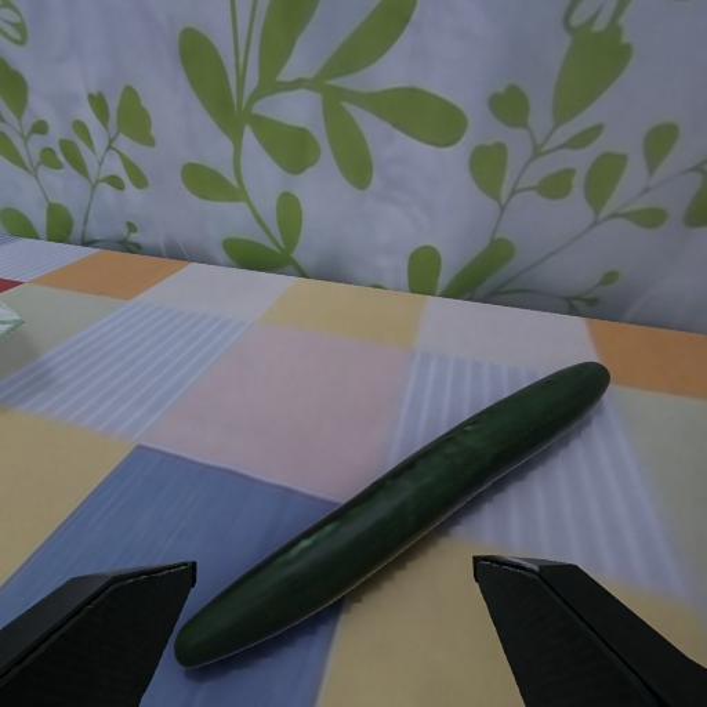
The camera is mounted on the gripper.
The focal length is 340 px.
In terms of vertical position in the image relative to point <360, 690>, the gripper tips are further up.
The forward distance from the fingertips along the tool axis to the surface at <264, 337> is 0.208 m.
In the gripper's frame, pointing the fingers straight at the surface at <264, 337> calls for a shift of 0.074 m to the left and 0.084 m up.
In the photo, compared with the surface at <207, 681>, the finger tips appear higher.
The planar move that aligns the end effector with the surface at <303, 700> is 0.014 m to the left and 0.066 m down.
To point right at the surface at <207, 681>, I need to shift 0.050 m to the left and 0.063 m down.
